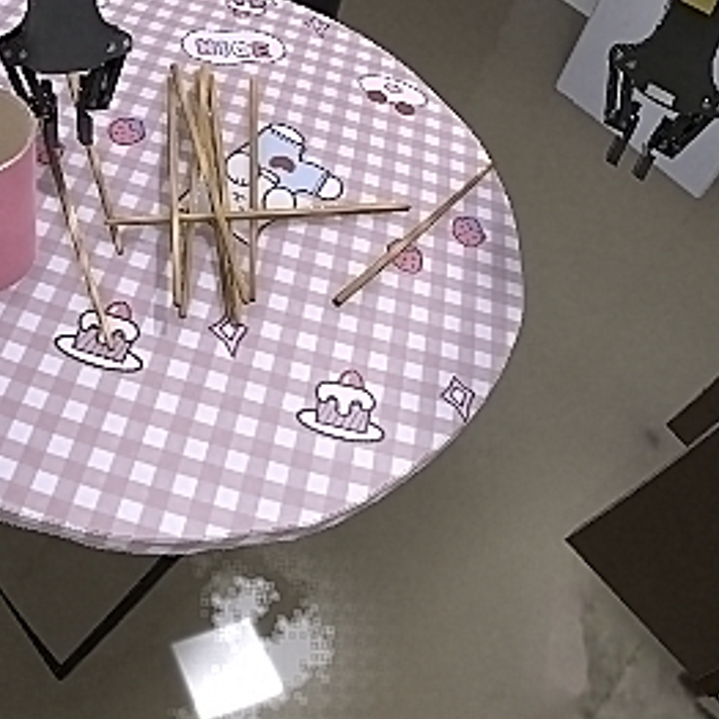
For my depth test, please say which of the spot at pixel x=100, y=314 and the spot at pixel x=596, y=48 is the farther object.
=> the spot at pixel x=596, y=48
Work out how far the spot at pixel x=665, y=100 is from the camera's viewpoint. (in millimetres)
=> 497 mm
Depth reading at the spot at pixel x=253, y=185, in millimetres?
=> 585 mm
Give the depth of the spot at pixel x=15, y=124 relative to the camera. (in millimetres)
=> 440 mm
Q: distance between the spot at pixel x=15, y=124 and the spot at pixel x=627, y=56, in millimetres?
=> 403 mm
Please determine how far apart the spot at pixel x=596, y=48 and the spot at pixel x=627, y=61 are. (in millimetres)
=> 1776 mm
In this picture, how far from the camera is the spot at pixel x=627, y=61, in millimetres?
=> 492 mm
Estimate the distance that separates the spot at pixel x=100, y=314 and the spot at pixel x=253, y=185. (in millimetres)
=> 167 mm
